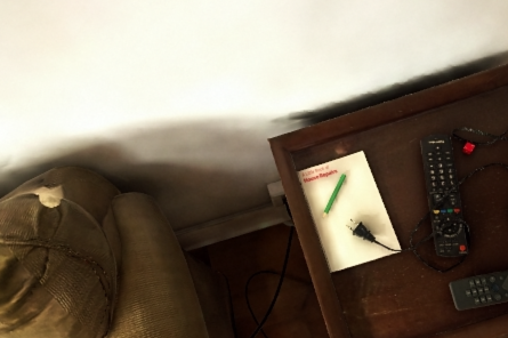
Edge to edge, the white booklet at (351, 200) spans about 123 millimeters.
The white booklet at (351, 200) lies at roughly 794 millimeters from the camera.
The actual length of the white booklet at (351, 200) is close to 186 millimeters.
